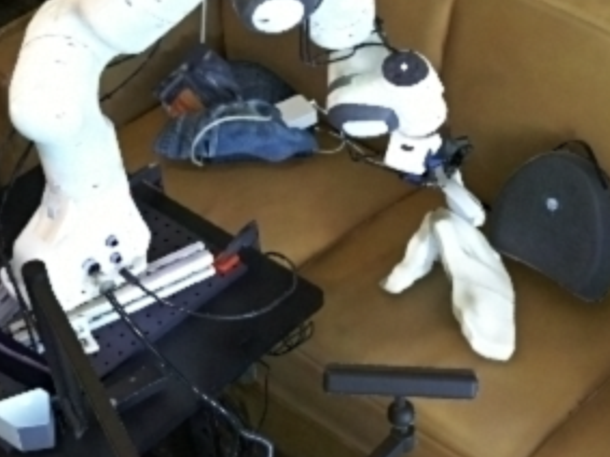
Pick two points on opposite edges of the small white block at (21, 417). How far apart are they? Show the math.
Actual size ≈ 7.5 cm
Endpoints: (16, 397), (30, 450)
Apparent size = sqrt((30 - 16)^2 + (450 - 397)^2) = 55 px
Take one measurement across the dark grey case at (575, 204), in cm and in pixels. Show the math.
Actual size ≈ 22.1 cm
Endpoints: (538, 269), (599, 164)
Apparent size = sqrt((599 - 538)^2 + (269 - 164)^2) = 121 px
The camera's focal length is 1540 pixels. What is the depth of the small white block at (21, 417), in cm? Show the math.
Depth = focal length * actual size / apparent size = 1540 * 7.5 / 55 = 210.0 cm
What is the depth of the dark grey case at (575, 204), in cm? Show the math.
Depth = focal length * actual size / apparent size = 1540 * 22.1 / 121 = 281.3 cm
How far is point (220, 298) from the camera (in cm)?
234.2
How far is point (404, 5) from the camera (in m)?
2.919
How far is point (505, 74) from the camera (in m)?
2.791
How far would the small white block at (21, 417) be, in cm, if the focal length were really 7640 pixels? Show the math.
Depth = focal length * actual size / apparent size = 7640 * 7.5 / 55 = 1041.8 cm
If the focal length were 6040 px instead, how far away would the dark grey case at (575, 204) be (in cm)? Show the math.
Depth = focal length * actual size / apparent size = 6040 * 22.1 / 121 = 1103.2 cm
